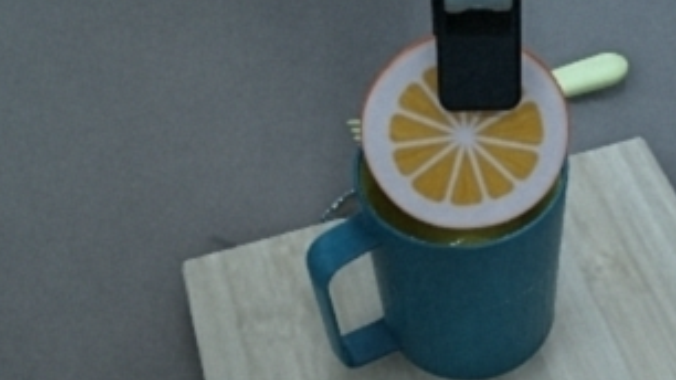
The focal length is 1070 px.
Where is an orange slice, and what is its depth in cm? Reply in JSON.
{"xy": [440, 175], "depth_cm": 29.4}
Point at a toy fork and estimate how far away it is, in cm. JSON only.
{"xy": [593, 80], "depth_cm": 58.2}
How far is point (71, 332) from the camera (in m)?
0.509
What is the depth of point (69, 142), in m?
0.584
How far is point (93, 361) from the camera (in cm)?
49.9
